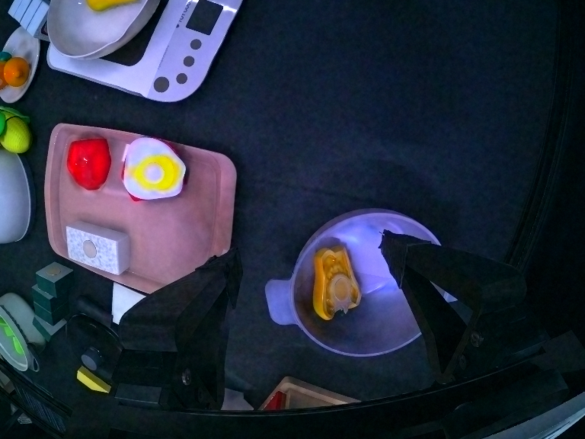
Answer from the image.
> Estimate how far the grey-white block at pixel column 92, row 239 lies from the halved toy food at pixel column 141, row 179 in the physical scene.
Around 9.2 centimetres, point to point.
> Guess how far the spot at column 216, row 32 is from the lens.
Its depth is about 19.1 centimetres.
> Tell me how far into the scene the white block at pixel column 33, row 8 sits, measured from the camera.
Depth: 17.0 centimetres.
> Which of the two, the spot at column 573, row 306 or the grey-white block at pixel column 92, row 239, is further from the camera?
It's the grey-white block at pixel column 92, row 239.
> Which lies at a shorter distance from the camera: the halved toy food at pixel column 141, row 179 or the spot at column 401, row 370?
It's the halved toy food at pixel column 141, row 179.
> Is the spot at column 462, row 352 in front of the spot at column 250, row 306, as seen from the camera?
Yep.
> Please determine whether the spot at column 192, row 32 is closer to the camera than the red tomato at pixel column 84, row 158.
Yep.
